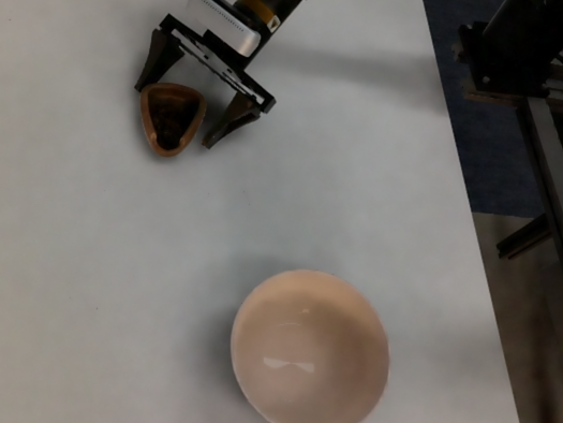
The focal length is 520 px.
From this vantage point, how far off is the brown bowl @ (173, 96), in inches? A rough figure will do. Somewhere near 24 inches.
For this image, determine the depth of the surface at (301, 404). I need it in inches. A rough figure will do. Somewhere near 20 inches.
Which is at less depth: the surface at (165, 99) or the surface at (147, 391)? The surface at (147, 391) is closest.
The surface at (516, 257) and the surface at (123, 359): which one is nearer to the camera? That would be the surface at (123, 359).
